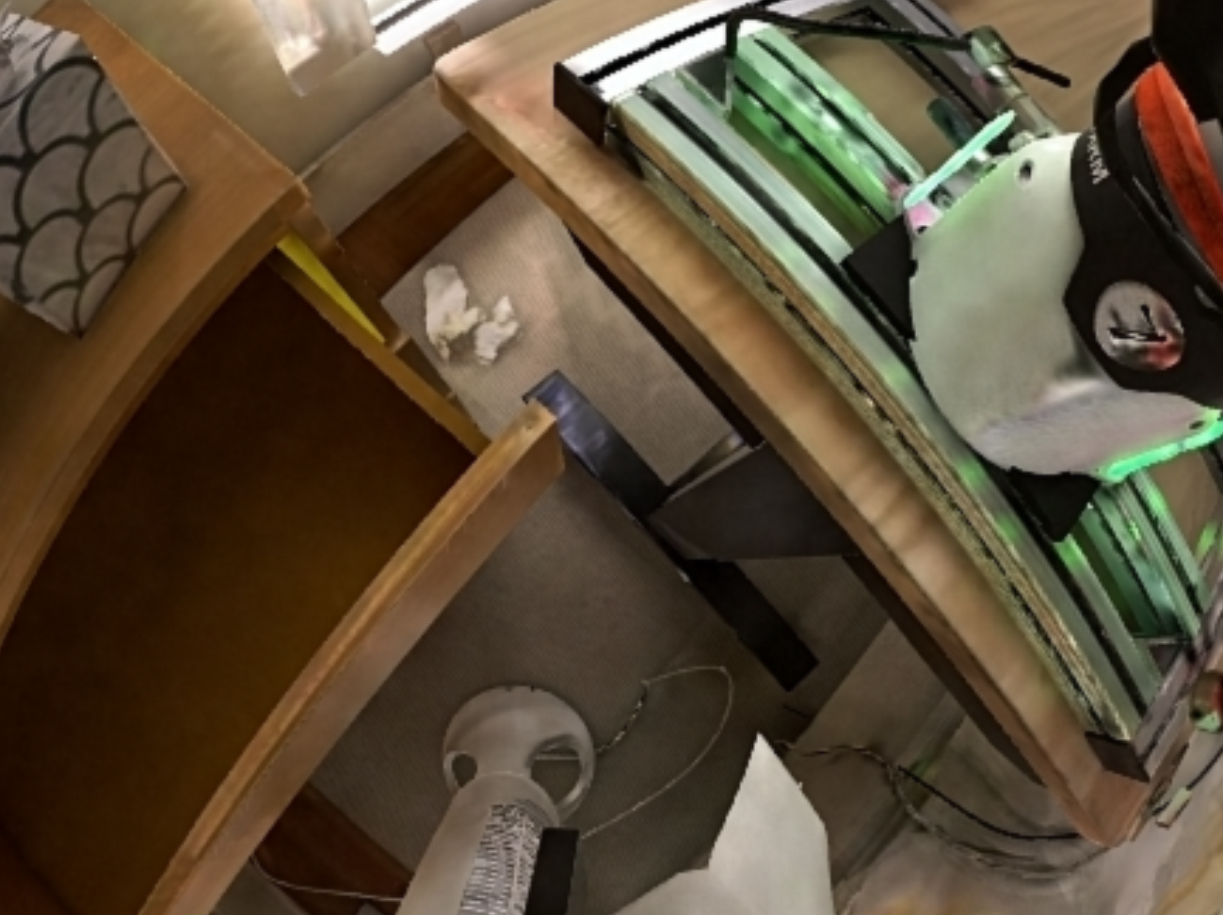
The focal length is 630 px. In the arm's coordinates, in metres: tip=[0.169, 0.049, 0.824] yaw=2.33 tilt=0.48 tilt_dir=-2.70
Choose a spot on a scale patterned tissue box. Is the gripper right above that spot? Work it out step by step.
Scale patterned tissue box: at (29, 204)
Where the gripper would land: (577, 604)
Gap right in the picture ~ -0.283 m
Gap up in the picture ~ 0.210 m
Picture right, in the arm's axes = (cos(yaw), sin(yaw)) = (cos(2.33), sin(2.33)) = (-0.688, 0.725)
Picture up, in the arm's axes = (-sin(yaw), cos(yaw)) = (-0.725, -0.688)
Move = gap right * picture right + gap up * picture up = -0.283 * (-0.688, 0.725) + 0.210 * (-0.725, -0.688) = (0.042, -0.350) m
New position = tip + move = (0.169, 0.049) + (0.042, -0.350) = (0.211, -0.301) m
Distance to move = sqrt(0.042**2 + (-0.350)**2) = 0.353 m
Lined up (within 0.02 m)? 0.353 >= 0.02, so no
